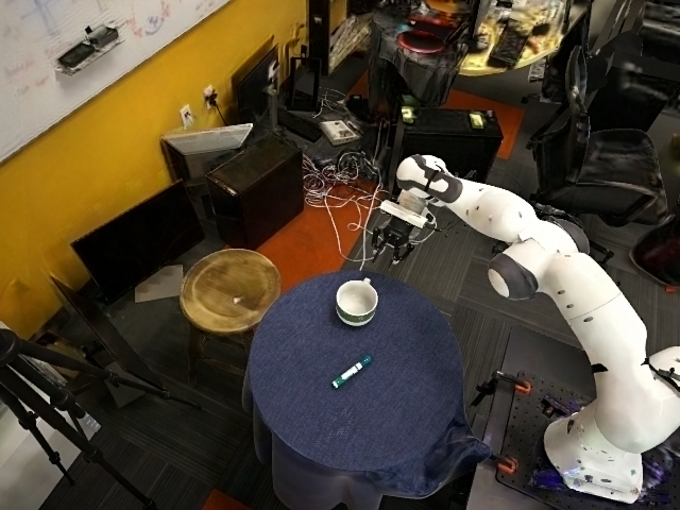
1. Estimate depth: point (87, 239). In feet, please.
6.0 feet
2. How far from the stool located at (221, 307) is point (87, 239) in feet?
2.3 feet
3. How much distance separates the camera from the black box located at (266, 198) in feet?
7.4 feet
